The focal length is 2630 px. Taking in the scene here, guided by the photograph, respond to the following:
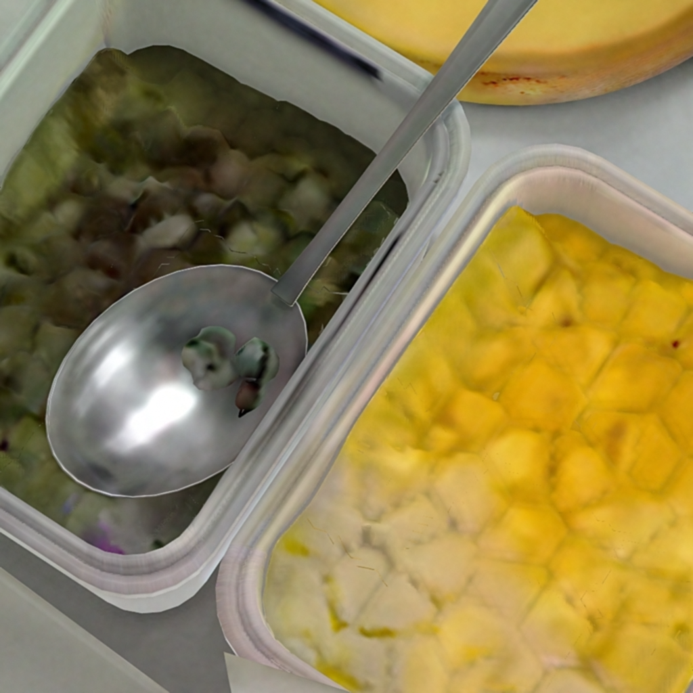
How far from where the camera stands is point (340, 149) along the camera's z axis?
939 millimetres

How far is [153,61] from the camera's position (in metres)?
0.966

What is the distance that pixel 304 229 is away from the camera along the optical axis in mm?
932

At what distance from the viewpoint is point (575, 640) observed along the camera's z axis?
847mm

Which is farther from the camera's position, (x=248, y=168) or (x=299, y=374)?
(x=248, y=168)

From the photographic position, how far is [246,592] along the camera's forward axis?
33.21 inches

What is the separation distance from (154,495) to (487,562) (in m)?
0.111

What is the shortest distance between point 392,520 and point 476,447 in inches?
1.54

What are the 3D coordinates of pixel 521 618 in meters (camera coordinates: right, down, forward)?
(0.057, 0.088, 0.854)

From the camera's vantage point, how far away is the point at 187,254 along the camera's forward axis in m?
0.933

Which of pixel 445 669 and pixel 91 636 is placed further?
pixel 445 669

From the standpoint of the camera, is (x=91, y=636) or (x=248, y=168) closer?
(x=91, y=636)

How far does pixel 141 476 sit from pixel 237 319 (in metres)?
0.064

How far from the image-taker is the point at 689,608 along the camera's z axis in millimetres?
850

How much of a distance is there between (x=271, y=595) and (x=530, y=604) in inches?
3.33

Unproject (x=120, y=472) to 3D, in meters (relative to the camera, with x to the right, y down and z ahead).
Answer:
(-0.074, 0.041, 0.867)

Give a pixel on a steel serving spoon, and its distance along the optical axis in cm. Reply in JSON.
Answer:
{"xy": [126, 431], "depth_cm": 87.6}

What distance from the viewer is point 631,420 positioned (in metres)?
0.879
